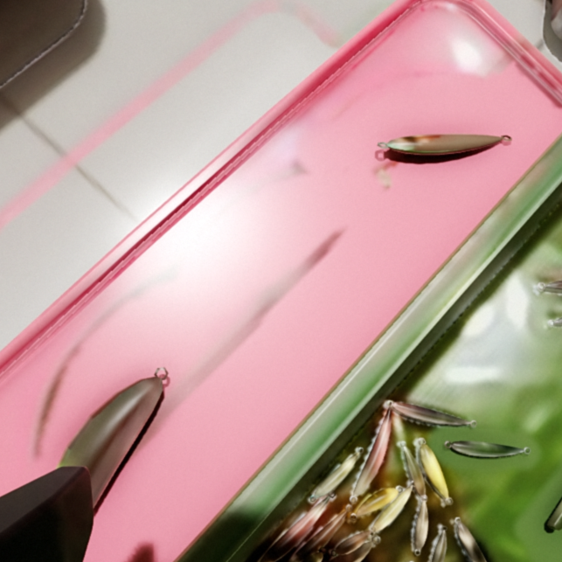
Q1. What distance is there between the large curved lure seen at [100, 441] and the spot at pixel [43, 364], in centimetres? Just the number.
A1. 3.1

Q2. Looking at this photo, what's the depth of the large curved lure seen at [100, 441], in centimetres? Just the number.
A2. 18.8

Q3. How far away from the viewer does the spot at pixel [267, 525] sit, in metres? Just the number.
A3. 0.195

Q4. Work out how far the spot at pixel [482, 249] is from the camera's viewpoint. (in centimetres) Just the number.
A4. 16.4

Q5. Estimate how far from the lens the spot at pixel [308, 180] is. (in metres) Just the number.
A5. 0.219

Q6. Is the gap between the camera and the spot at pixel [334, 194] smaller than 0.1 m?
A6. No

